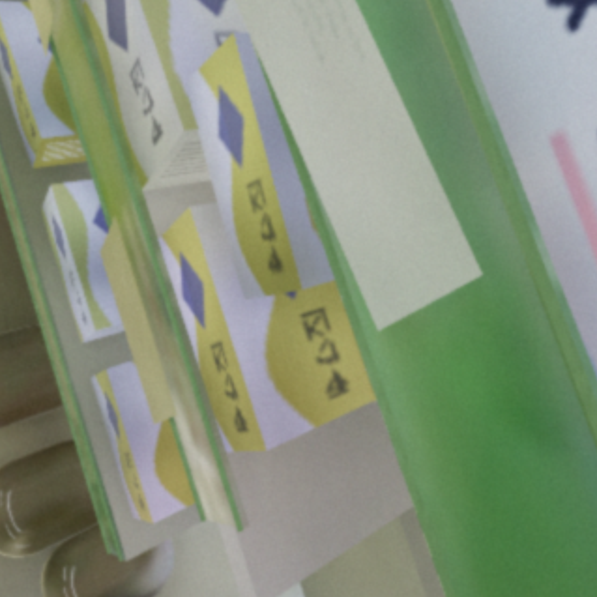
<question>Camera-to-spot at (300, 350) range (centimeters)?</question>
<answer>Roughly 25.1 centimeters</answer>
<question>The spot at (68, 594) — depth (centimeters)?</question>
<answer>Roughly 59.8 centimeters</answer>
<question>distance from the spot at (300, 350) to the spot at (73, 232) (centimeters)?</question>
<answer>Roughly 24.5 centimeters</answer>
<question>Say how far the spot at (68, 594) is from the spot at (64, 131). (in centimeters)</question>
<answer>Roughly 41.4 centimeters</answer>
<question>I'd like the distance from the camera to the spot at (73, 232). (in centimeters)</question>
<answer>Roughly 43.1 centimeters</answer>
